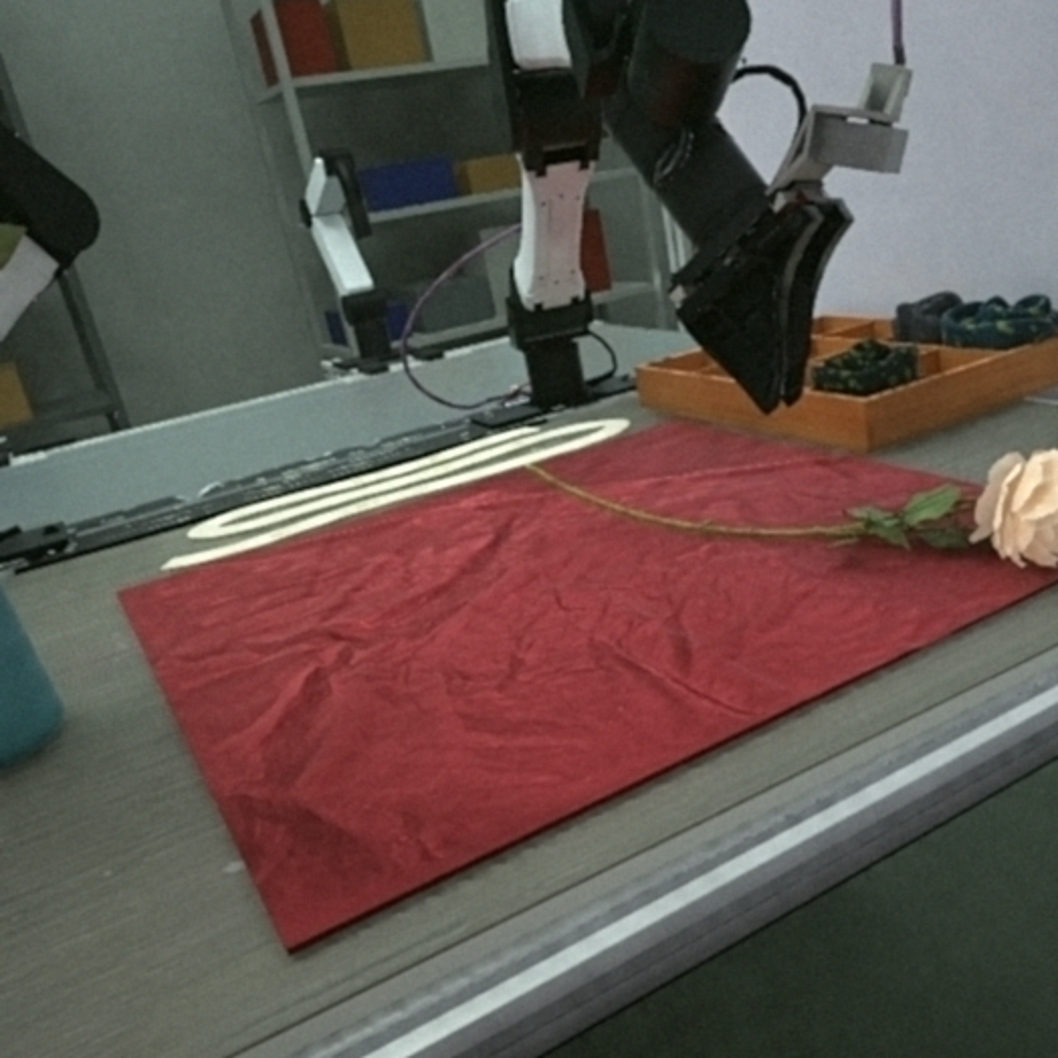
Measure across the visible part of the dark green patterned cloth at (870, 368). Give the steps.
True size ~ 8.7 cm
Opposite edges: (810, 368), (918, 368)
Apparent size = 918 - 810 = 108 px
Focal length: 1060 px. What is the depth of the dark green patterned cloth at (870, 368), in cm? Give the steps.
Distance from the camera = focal length * true size / apparent size = 1060 * 8.7 / 108 = 85.4 cm
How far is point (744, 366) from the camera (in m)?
0.65
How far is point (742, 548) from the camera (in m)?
0.69
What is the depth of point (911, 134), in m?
1.06
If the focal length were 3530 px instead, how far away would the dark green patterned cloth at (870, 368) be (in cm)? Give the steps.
Distance from the camera = focal length * true size / apparent size = 3530 * 8.7 / 108 = 284.4 cm
